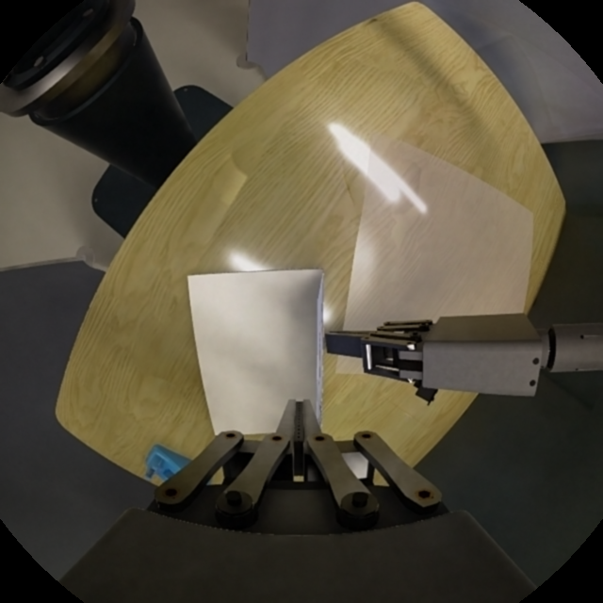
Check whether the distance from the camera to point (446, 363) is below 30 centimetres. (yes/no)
Yes

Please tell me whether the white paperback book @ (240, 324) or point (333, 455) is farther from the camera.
It's the white paperback book @ (240, 324).

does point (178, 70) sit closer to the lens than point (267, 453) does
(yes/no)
No

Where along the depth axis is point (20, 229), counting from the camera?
Looks like 68.6 centimetres.

